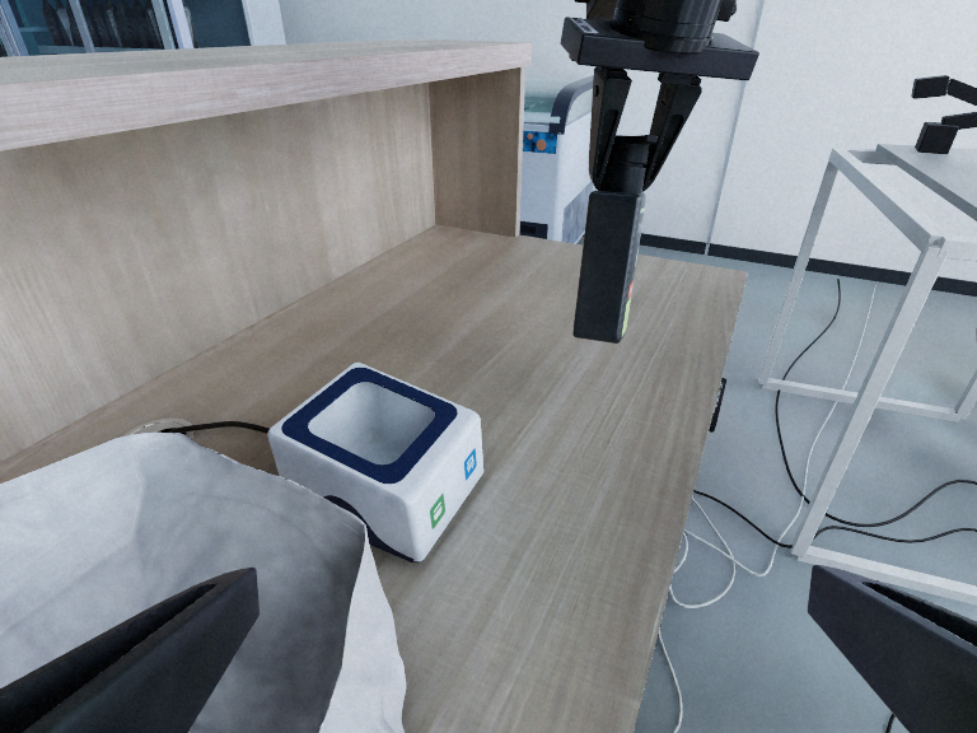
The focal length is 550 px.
What forward distance along the gripper's axis separates the fingertips from the point at x=699, y=458?
[1] 153 mm
[2] 324 mm
[3] 72 mm
[4] 34 mm

2

left or right of the jaws: the white barcode scanner at x=388, y=482
[1] left
[2] right

1

Relative to where the hand is now, is the dark pump bottle at x=602, y=228 left or right?
[1] right
[2] left

1

Still short of the white barcode scanner at x=388, y=482 after the jaws advance 100 mm straight ahead?
[1] Yes
[2] No

1

Forward gap along the approach axis between gripper tips and the dark pump bottle at x=602, y=228?
[1] 393 mm
[2] 276 mm

2

